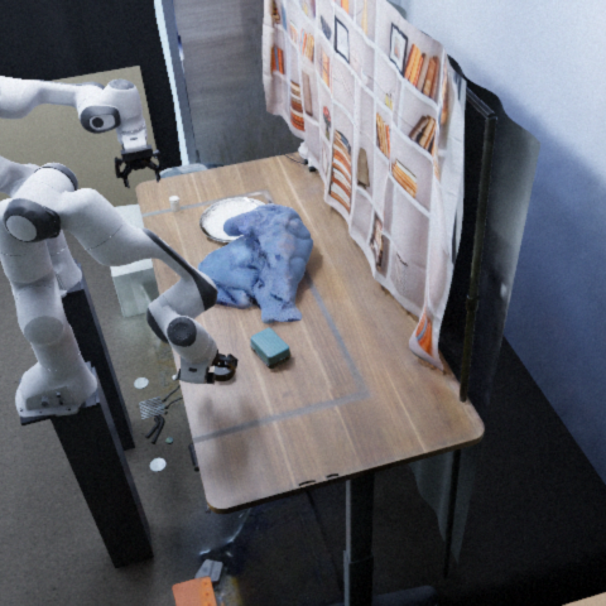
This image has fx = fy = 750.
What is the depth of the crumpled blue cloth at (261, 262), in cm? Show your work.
Real size ≈ 32.6 cm
Endpoints: (208, 254), (305, 269)
Size in the image = √((305 − 208)² + (269 − 254)²) = 98 px
Depth = focal length × real size / size in the image = 750 × 32.6 / 98 = 249.5 cm
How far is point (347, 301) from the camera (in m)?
2.34
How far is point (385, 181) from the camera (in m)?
2.15
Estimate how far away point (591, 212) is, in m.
2.51
